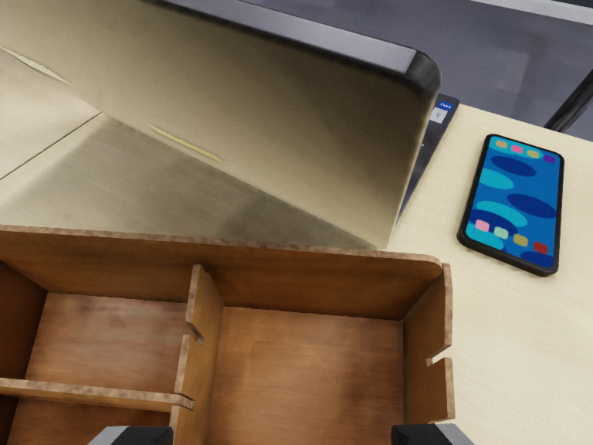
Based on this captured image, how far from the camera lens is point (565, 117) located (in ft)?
3.17

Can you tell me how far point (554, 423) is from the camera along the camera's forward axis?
20.6 cm

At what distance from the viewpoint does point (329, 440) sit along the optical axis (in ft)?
0.51

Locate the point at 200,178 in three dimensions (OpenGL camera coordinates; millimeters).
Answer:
(-99, 46, -328)

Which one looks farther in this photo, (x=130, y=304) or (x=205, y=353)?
(x=130, y=304)

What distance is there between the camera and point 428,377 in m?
0.13

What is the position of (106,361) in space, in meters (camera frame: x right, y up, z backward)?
(-0.100, -0.073, -0.166)

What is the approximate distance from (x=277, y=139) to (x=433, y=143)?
0.29 m

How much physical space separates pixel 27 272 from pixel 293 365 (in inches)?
5.52

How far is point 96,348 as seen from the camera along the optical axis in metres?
0.17

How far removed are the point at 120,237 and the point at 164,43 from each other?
7.4cm

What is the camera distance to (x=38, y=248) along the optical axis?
0.440 ft

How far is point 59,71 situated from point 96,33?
16.8 centimetres

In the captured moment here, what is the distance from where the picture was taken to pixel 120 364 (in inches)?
6.51

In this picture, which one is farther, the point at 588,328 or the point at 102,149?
the point at 102,149

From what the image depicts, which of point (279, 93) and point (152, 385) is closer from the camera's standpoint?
point (279, 93)

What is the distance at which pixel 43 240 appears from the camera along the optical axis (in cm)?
12.8
